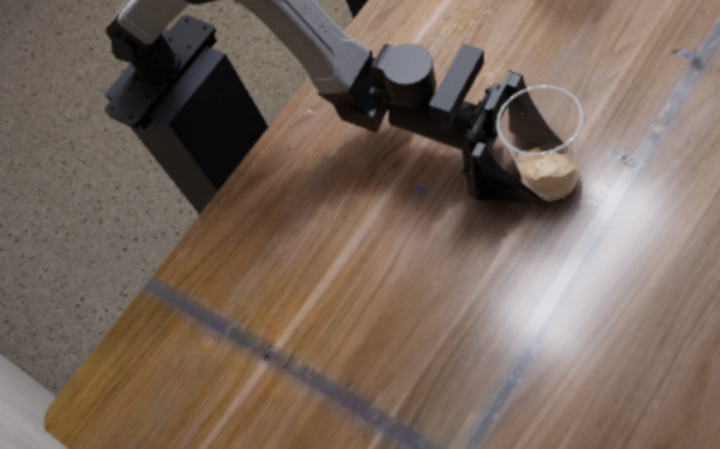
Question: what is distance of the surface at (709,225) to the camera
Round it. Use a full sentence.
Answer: The surface at (709,225) appears at a camera distance of 44 inches.

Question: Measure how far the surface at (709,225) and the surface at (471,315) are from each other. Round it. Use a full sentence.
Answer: The surface at (709,225) and the surface at (471,315) are 11 inches apart.

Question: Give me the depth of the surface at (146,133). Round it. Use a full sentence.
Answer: The surface at (146,133) has a depth from the camera of 60 inches.

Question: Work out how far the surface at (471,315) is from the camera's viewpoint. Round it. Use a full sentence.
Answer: From the look of it, the surface at (471,315) is 45 inches from the camera.

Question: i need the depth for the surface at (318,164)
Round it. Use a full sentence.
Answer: From the lens, the surface at (318,164) is about 51 inches away.

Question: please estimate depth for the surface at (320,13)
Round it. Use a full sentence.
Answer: The distance from the camera to the surface at (320,13) is 45 inches.

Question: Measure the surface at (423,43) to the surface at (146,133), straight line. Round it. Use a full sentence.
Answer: As the crow flies, the surface at (423,43) to the surface at (146,133) is 18 inches.

